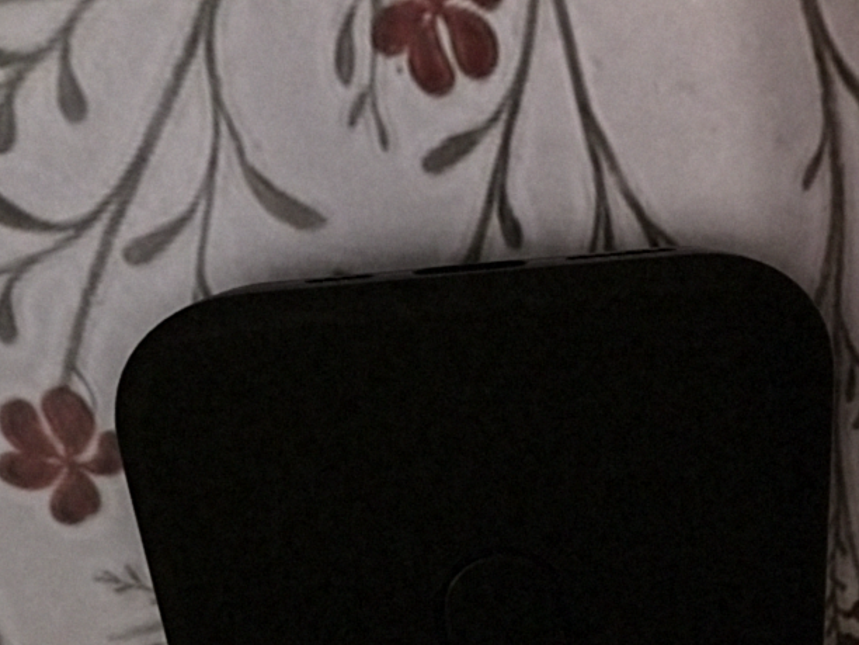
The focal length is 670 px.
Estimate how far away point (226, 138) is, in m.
0.078
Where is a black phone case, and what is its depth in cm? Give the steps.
Location: (588, 500)
Endpoints: (149, 573), (826, 573)
Size in the image = 826 − 149 = 677 px
True size ≈ 7.4 cm
Distance from the camera = focal length × true size ÷ size in the image = 670 × 7.4 ÷ 677 = 7.3 cm
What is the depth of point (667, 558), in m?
0.074
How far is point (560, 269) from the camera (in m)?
0.067
